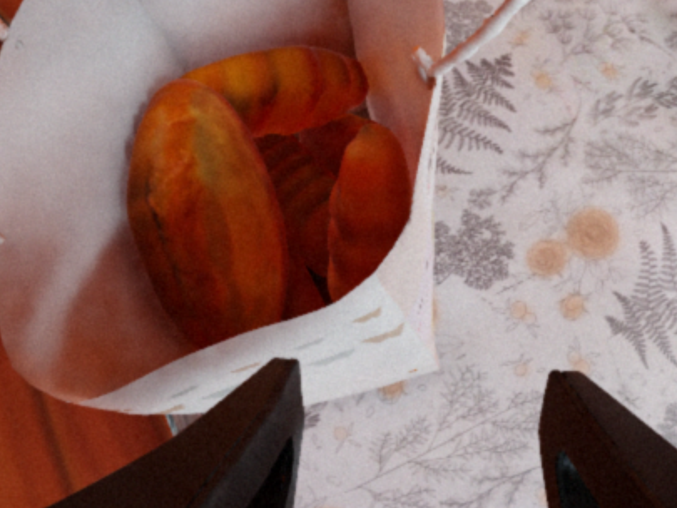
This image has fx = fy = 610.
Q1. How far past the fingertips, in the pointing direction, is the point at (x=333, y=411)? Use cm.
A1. 22.4 centimetres.

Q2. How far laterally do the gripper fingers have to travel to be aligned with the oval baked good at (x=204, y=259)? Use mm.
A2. Left by 102 millimetres.

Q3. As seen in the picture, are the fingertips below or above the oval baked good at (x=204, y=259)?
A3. Below.

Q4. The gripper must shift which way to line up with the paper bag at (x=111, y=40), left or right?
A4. Left.

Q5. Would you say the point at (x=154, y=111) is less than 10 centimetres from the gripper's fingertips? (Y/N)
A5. N.

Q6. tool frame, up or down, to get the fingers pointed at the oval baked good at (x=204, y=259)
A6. Down.

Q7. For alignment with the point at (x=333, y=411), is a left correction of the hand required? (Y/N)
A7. Y.

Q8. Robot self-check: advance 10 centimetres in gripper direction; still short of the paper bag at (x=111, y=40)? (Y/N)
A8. Y.

